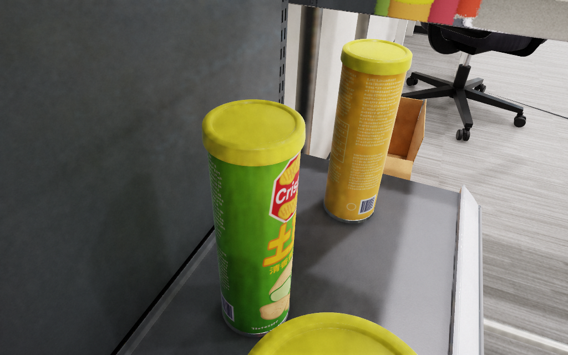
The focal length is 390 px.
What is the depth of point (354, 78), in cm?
39.1
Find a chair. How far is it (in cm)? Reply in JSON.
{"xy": [483, 37], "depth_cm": 142.4}
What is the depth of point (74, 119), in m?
0.237
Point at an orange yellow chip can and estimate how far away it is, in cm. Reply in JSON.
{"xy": [368, 97], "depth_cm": 39.4}
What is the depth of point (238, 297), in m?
0.336
